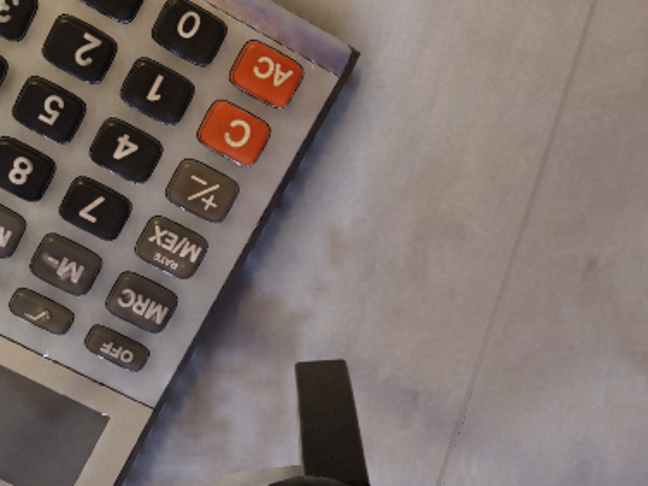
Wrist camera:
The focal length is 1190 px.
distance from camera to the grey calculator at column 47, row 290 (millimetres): 252
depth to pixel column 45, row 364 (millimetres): 255
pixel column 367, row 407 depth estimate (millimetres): 283
